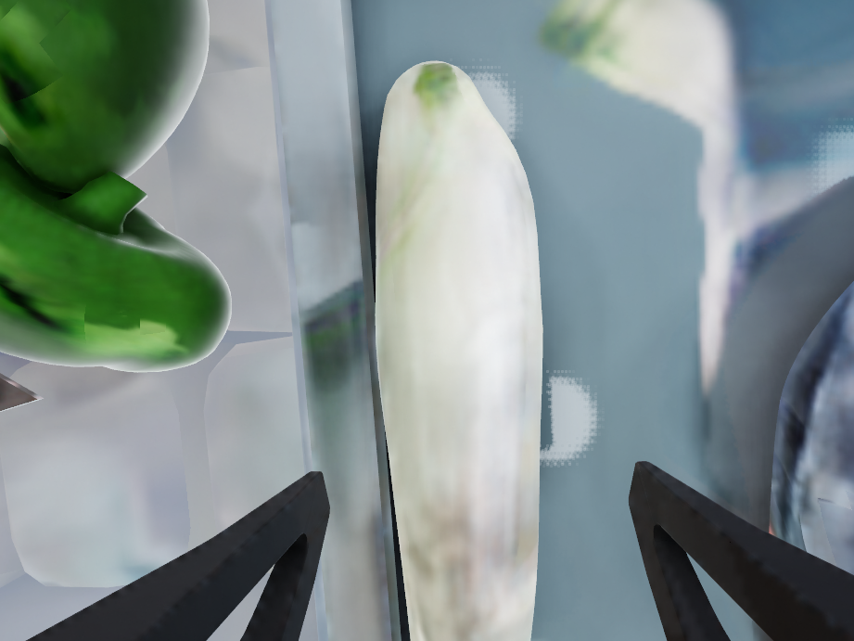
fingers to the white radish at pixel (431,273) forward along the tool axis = 6 cm
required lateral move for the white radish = Left
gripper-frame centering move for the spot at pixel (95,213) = 11 cm left / 6 cm up
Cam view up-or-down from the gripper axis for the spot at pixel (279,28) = Up
